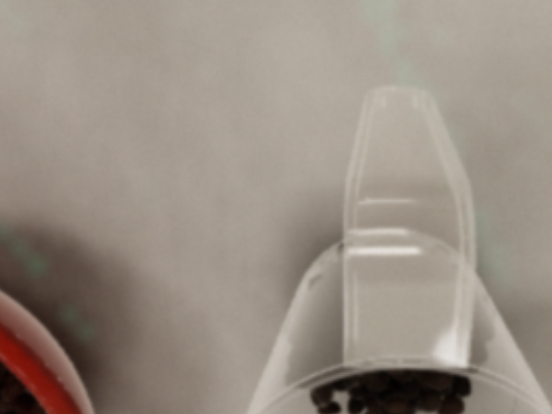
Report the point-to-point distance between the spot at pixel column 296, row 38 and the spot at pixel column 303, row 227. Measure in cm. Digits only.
6.3
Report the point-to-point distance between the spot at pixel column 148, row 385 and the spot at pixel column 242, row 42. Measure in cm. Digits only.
13.2
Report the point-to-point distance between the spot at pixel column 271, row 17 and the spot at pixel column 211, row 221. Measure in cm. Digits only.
7.1
